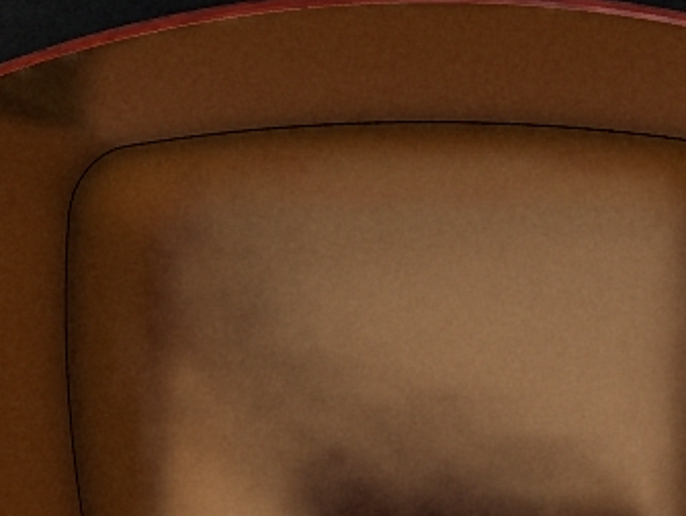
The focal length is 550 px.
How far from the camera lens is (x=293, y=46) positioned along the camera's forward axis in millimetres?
86

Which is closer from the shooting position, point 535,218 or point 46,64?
point 46,64

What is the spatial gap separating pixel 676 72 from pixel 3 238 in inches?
5.41

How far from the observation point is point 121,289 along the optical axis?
129 mm

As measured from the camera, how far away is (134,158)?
0.433ft

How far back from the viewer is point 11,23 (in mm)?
155

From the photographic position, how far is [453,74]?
9.4 centimetres

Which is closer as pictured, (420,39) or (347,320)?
(420,39)

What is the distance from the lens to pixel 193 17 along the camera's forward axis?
75 mm

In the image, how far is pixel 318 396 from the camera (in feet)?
0.39

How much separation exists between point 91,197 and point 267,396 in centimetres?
6.9

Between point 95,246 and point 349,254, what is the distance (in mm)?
66

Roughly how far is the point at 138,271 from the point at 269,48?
67 mm

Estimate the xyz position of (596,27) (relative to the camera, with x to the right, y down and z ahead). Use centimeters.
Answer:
(3.5, -3.6, 7.1)

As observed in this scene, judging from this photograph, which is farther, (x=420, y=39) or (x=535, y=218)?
(x=535, y=218)

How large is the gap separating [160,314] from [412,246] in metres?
0.06

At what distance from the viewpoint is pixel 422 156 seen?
0.390 ft

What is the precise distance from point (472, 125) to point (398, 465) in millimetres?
76

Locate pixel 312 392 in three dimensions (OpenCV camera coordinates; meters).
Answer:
(-0.007, 0.029, 0.118)

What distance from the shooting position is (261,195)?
0.408ft

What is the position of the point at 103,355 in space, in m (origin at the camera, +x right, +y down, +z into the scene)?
(-0.061, 0.022, 0.128)
